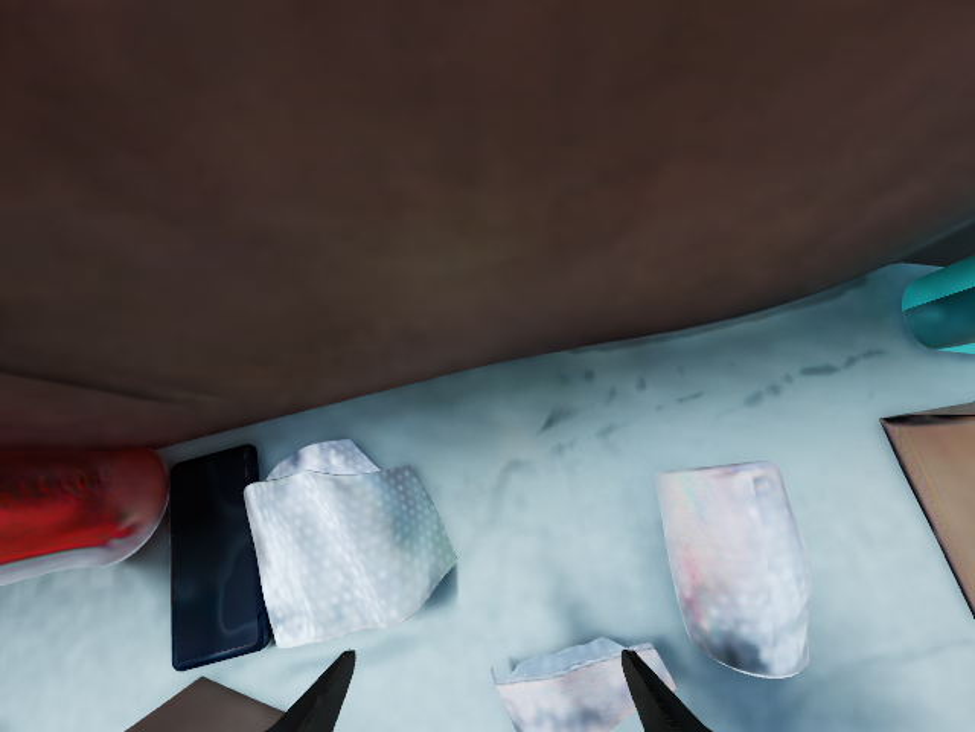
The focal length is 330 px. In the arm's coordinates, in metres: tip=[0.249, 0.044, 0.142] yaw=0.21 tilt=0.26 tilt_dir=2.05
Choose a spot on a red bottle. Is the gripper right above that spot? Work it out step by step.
Red bottle: at (107, 511)
Spot straight below the gripper: (501, 527)
Gap right in the image ≈ -0.292 m
Gap up in the image ≈ 0.018 m
Image right, in the arm's axes = (cos(yaw), sin(yaw)) = (cos(0.21), sin(0.21)) = (0.978, 0.208)
Image up, in the arm's axes = (-sin(yaw), cos(yaw)) = (-0.208, 0.978)
Move = gap right × image right + gap up × image up = -0.292 × (0.978, 0.208) + 0.018 × (-0.208, 0.978) = (-0.289, -0.043) m
Target = tip + move = (0.249, 0.044) + (-0.289, -0.043) = (-0.040, 0.001) m
Distance to move = √((-0.289)² + (-0.043)²) = 0.292 m
Lined up (within 0.02 m)? 0.292 ≥ 0.02, so no
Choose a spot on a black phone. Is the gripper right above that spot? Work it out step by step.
Black phone: at (218, 621)
Spot straight below the gripper: (501, 527)
Gap right in the image ≈ -0.221 m
Gap up in the image ≈ -0.067 m
Image right, in the arm's axes = (cos(yaw), sin(yaw)) = (cos(0.21), sin(0.21)) = (0.978, 0.208)
Image up, in the arm's axes = (-sin(yaw), cos(yaw)) = (-0.208, 0.978)
Move = gap right × image right + gap up × image up = -0.221 × (0.978, 0.208) + (-0.067) × (-0.208, 0.978) = (-0.202, -0.111) m
Target = tip + move = (0.249, 0.044) + (-0.202, -0.111) = (0.047, -0.067) m
Distance to move = √((-0.202)² + (-0.111)²) = 0.230 m
Lined up (within 0.02 m)? 0.230 ≥ 0.02, so no
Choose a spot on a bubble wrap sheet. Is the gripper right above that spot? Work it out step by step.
Bubble wrap sheet: at (387, 540)
Spot straight below the gripper: (501, 527)
Gap right in the image ≈ -0.075 m
Gap up in the image ≈ 0.003 m
Image right, in the arm's axes = (cos(yaw), sin(yaw)) = (cos(0.21), sin(0.21)) = (0.978, 0.208)
Image up, in the arm's axes = (-sin(yaw), cos(yaw)) = (-0.208, 0.978)
Move = gap right × image right + gap up × image up = -0.075 × (0.978, 0.208) + 0.003 × (-0.208, 0.978) = (-0.074, -0.013) m
Target = tip + move = (0.249, 0.044) + (-0.074, -0.013) = (0.175, 0.031) m
Distance to move = √((-0.074)² + (-0.013)²) = 0.075 m
Lined up (within 0.02 m)? 0.075 ≥ 0.02, so no
